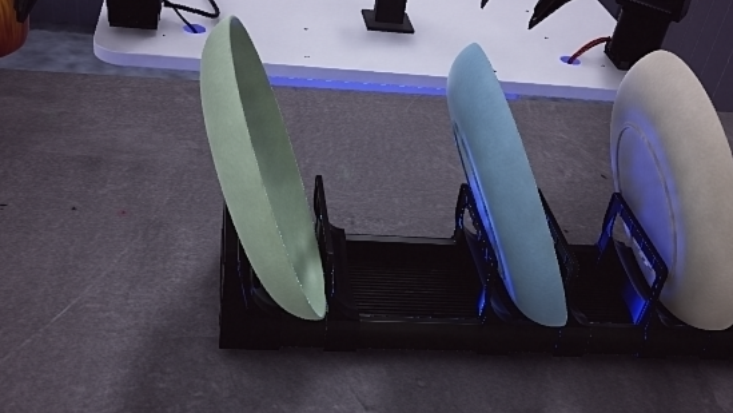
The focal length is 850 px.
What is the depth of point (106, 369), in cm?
53.9
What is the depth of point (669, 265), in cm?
57.8
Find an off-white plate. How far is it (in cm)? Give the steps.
Pixel: (688, 206)
Edges: (636, 61), (725, 328)
Size in pixels = √((725 − 636)² + (328 − 61)²) = 281 px
Physical size ≈ 18.7 cm
Distance = focal length × physical size / size in pixels = 850 × 18.7 / 281 = 56.6 cm
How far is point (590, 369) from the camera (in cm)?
60.3
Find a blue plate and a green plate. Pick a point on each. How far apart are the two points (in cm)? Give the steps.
Blue plate: pixel (478, 134), depth ≈ 49.8 cm
Green plate: pixel (261, 222), depth ≈ 46.1 cm
Offset in the image plane ≈ 13.5 cm
Depth offset = 49.8 − 46.1 = 3.7 cm
Total distance = √(offset in the image plane² + depth offset²) = √(13.5² + 3.7²) = 14.0 cm
